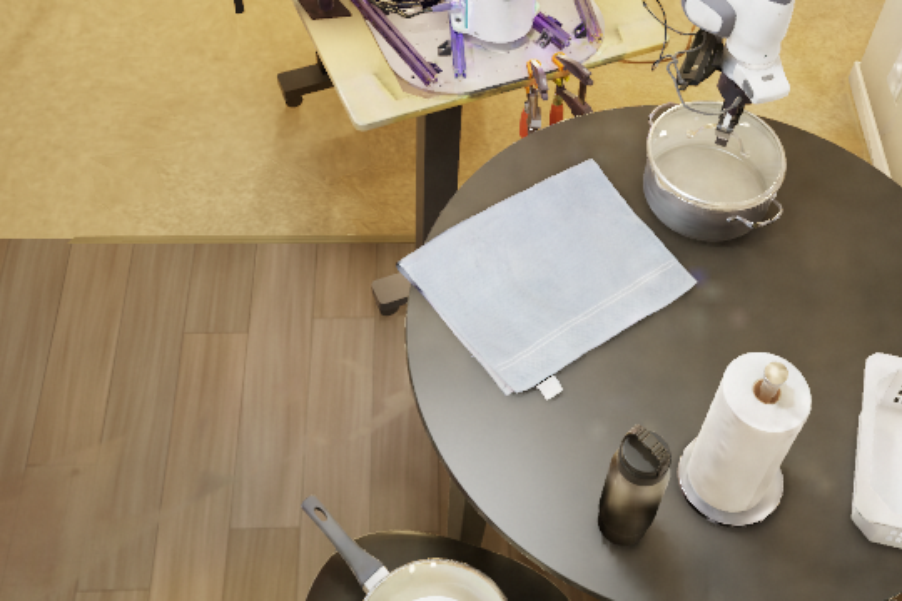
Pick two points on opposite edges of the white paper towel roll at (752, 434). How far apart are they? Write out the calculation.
Physical size ≈ 12.5 cm
Opposite edges: (708, 412), (787, 452)
Size in pixels = √((787 − 708)² + (452 − 412)²) = 89 px
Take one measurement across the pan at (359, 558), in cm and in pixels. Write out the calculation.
Physical size ≈ 18.4 cm
Opposite edges: (311, 495), (377, 582)
Size in pixels = √((377 − 311)² + (582 − 495)²) = 109 px
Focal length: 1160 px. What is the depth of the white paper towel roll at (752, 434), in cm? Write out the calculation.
Distance from the camera = focal length × physical size ÷ size in pixels = 1160 × 12.5 ÷ 89 = 162.9 cm
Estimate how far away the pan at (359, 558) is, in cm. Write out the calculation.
Distance from the camera = focal length × physical size ÷ size in pixels = 1160 × 18.4 ÷ 109 = 195.8 cm
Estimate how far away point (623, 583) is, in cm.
174.3
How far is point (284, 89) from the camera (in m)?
3.129
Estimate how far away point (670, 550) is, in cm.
177.9
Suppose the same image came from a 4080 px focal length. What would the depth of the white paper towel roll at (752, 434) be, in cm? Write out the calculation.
Distance from the camera = focal length × physical size ÷ size in pixels = 4080 × 12.5 ÷ 89 = 573.0 cm
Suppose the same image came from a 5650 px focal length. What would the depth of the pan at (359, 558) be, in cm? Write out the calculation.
Distance from the camera = focal length × physical size ÷ size in pixels = 5650 × 18.4 ÷ 109 = 953.8 cm
